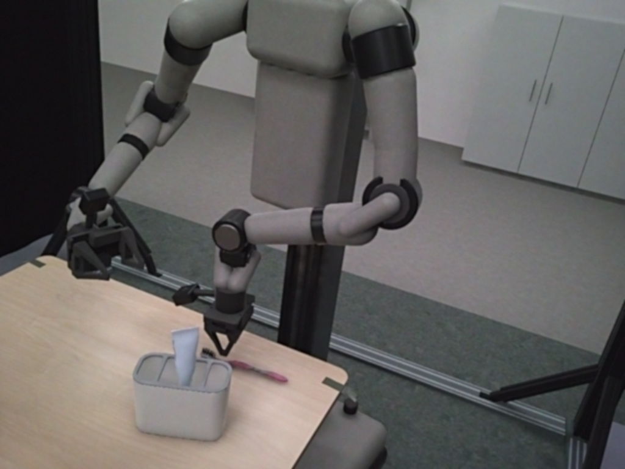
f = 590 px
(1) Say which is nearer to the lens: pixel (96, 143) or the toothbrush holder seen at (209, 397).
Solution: The toothbrush holder seen at (209, 397) is nearer.
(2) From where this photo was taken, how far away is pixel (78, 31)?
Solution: Pixel (78, 31) sits about 2.11 m away.
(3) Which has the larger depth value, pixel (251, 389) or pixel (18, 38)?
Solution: Pixel (18, 38) sits farther back.
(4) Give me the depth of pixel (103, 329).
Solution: That's 1.20 m.
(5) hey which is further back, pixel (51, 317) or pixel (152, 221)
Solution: The farther one is pixel (152, 221).
